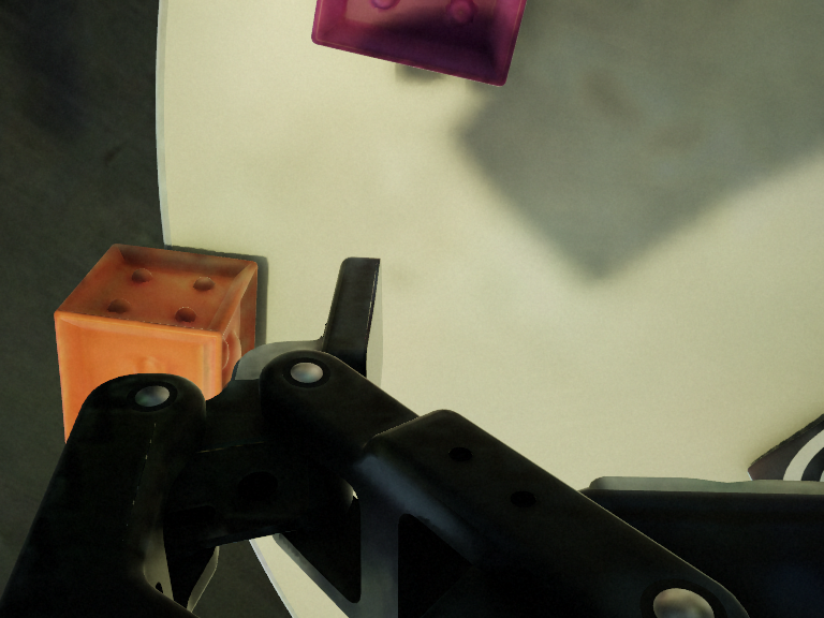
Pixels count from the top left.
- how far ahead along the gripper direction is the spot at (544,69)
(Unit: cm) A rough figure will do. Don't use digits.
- Fourteen centimetres.
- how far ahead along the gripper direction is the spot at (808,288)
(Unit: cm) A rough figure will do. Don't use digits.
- Fourteen centimetres.
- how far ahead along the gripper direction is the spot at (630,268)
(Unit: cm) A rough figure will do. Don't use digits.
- Fourteen centimetres.
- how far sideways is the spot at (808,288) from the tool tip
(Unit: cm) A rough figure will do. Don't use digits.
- Right ten centimetres.
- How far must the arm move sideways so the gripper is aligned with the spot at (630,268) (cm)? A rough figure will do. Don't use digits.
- Right four centimetres.
